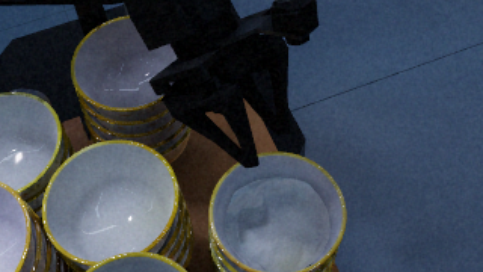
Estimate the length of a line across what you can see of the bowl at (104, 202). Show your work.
Physical size ≈ 11.9 cm
Edges: (42, 215), (177, 187)
Apparent size = √((177 - 42)² + (215 - 187)²) = 138 px
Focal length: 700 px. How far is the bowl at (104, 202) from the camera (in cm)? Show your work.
Distance from the camera = focal length × physical size / apparent size = 700 × 11.9 / 138 = 60.4 cm
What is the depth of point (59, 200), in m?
0.633
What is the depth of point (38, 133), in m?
0.733
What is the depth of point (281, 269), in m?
0.625
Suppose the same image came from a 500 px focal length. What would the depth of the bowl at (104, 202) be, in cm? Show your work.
Distance from the camera = focal length × physical size / apparent size = 500 × 11.9 / 138 = 43.1 cm
